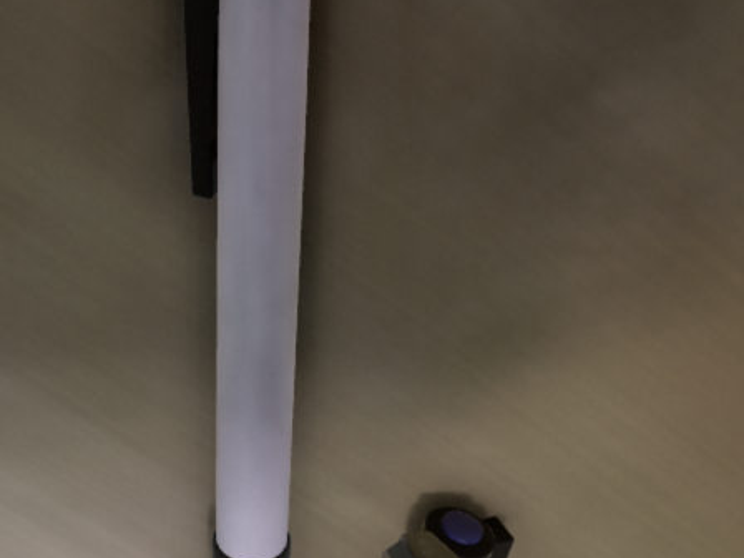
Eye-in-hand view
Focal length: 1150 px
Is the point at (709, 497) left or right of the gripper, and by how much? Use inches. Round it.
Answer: Right 3 in.
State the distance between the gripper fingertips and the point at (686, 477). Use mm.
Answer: 84 mm.
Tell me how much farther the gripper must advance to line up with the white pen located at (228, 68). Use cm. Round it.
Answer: 4 cm.
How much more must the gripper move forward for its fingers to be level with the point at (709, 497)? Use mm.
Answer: 30 mm.
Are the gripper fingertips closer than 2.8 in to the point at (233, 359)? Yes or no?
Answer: Yes.
